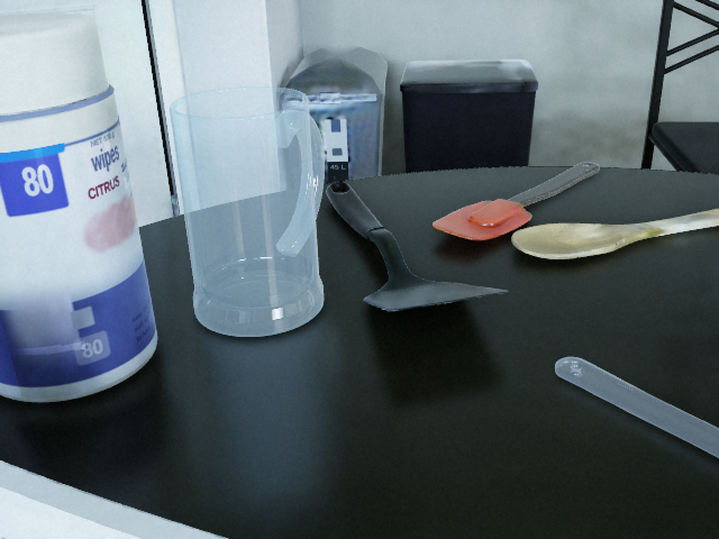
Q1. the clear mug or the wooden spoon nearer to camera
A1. the clear mug

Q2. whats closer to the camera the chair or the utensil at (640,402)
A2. the utensil

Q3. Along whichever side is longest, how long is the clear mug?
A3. about 175 mm

